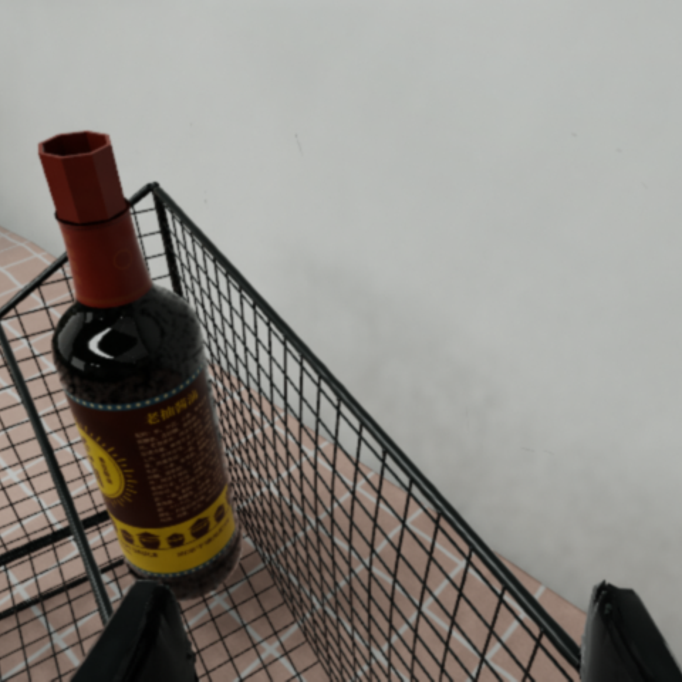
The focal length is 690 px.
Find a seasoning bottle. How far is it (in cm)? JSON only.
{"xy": [172, 533], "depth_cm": 33.1}
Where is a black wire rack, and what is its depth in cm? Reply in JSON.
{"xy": [401, 459], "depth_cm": 18.8}
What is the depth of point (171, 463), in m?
0.307
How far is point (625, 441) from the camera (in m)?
0.328
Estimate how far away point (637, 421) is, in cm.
31.8
